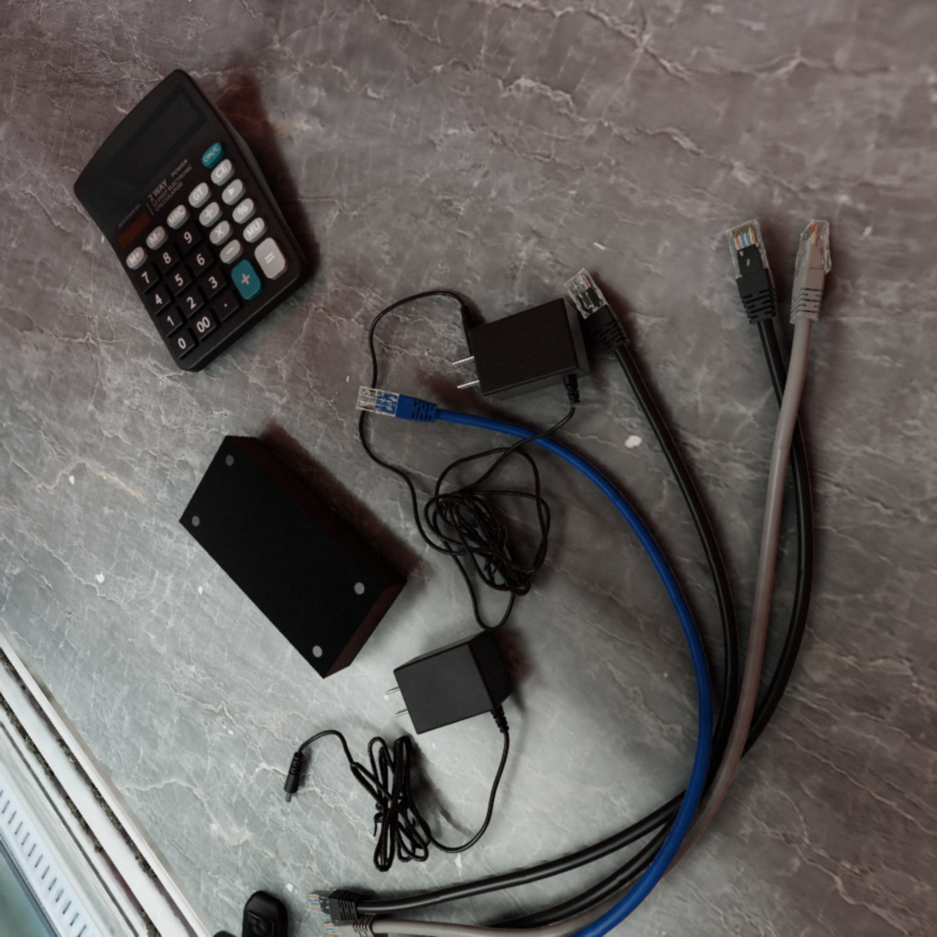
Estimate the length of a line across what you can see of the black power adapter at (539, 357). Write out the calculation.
Real span ~ 5.4 cm
Edges: (476, 372), (584, 347)
Span in the image = sqrt((584 - 476)**2 + (372 - 347)**2) = 111 px
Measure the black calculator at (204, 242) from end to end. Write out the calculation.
Real span ~ 15.2 cm
Edges: (128, 113), (254, 326)
Span in the image = sqrt((254 - 128)**2 + (326 - 113)**2) = 247 px
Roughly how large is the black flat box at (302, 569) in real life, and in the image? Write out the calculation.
Real span ~ 14.4 cm
Edges: (203, 476), (371, 634)
Span in the image = sqrt((371 - 203)**2 + (634 - 476)**2) = 231 px
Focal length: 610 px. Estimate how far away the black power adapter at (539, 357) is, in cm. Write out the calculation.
Distance from the camera = focal length * real span / span in the image = 610 * 5.4 / 111 = 29.7 cm
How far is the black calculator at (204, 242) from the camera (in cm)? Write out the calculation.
Distance from the camera = focal length * real span / span in the image = 610 * 15.2 / 247 = 37.5 cm
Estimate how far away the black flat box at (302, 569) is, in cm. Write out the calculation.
Distance from the camera = focal length * real span / span in the image = 610 * 14.4 / 231 = 38.0 cm
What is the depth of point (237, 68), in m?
0.402
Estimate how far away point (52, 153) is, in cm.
48.1
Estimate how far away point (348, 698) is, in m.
0.368
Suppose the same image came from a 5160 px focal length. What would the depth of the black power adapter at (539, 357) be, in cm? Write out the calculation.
Distance from the camera = focal length * real span / span in the image = 5160 * 5.4 / 111 = 251.0 cm
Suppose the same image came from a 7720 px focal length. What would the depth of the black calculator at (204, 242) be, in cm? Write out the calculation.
Distance from the camera = focal length * real span / span in the image = 7720 * 15.2 / 247 = 475.1 cm
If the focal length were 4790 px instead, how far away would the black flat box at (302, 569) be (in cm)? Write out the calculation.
Distance from the camera = focal length * real span / span in the image = 4790 * 14.4 / 231 = 298.6 cm
